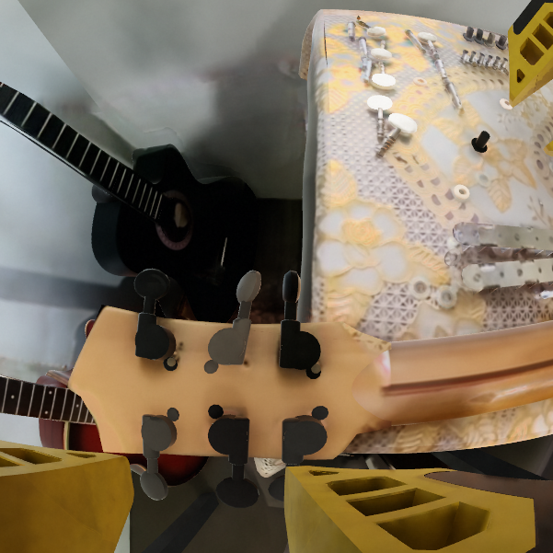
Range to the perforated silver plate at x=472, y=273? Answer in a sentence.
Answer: The distance from the camera to the perforated silver plate at x=472, y=273 is 0.158 meters.
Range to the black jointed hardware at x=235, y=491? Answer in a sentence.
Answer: The distance from the camera to the black jointed hardware at x=235, y=491 is 0.118 meters.
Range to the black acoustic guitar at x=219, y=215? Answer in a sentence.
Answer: The distance from the camera to the black acoustic guitar at x=219, y=215 is 0.739 meters.
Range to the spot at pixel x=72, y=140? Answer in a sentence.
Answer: The distance from the camera to the spot at pixel x=72, y=140 is 0.351 meters.
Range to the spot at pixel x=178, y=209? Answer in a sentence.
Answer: The distance from the camera to the spot at pixel x=178, y=209 is 0.681 meters.
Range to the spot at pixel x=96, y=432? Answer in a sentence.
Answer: The distance from the camera to the spot at pixel x=96, y=432 is 0.399 meters.
